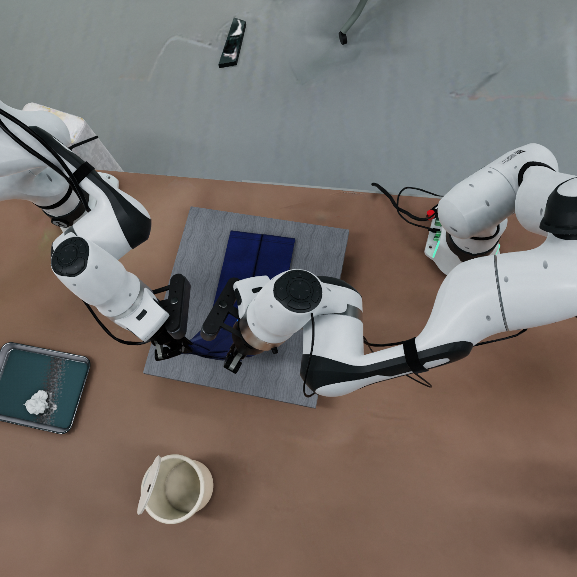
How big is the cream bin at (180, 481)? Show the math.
True size ≈ 16.7 cm
Edges: (142, 479), (208, 501)
Apparent size = √((208 - 142)² + (501 - 479)²) = 70 px
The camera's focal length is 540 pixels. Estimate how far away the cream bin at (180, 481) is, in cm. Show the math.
Depth = focal length × true size / apparent size = 540 × 16.7 / 70 = 128.8 cm
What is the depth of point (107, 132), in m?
2.587
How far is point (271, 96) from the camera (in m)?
2.552
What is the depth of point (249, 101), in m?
2.556
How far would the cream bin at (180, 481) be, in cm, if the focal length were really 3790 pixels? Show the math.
Depth = focal length × true size / apparent size = 3790 × 16.7 / 70 = 904.2 cm
